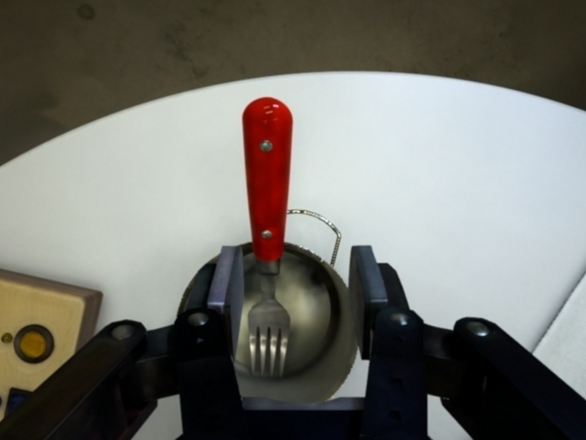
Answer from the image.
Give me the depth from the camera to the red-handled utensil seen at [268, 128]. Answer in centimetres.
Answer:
around 19 centimetres
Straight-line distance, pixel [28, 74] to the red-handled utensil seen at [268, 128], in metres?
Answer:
around 1.05 metres
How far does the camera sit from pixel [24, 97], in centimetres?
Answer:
around 105 centimetres
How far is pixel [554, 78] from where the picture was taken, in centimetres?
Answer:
around 107 centimetres
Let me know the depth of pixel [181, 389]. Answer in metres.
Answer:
around 0.10 metres
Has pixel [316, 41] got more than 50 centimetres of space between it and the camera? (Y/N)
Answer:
Y
